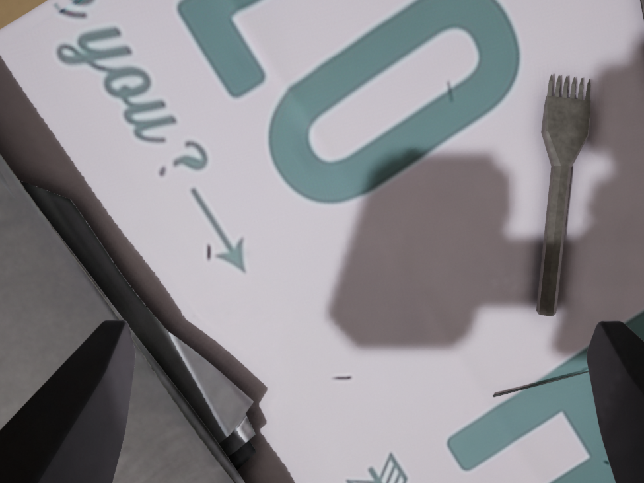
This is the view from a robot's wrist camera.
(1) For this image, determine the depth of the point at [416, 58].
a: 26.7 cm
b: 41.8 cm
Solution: a
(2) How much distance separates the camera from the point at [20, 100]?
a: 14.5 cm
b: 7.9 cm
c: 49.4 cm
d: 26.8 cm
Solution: d
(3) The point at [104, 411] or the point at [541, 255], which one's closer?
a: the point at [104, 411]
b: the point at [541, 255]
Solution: a
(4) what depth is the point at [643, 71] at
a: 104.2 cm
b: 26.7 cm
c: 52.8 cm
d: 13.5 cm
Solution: b
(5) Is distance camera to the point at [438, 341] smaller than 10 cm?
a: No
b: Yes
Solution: a
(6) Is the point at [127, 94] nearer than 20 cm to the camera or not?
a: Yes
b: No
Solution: b
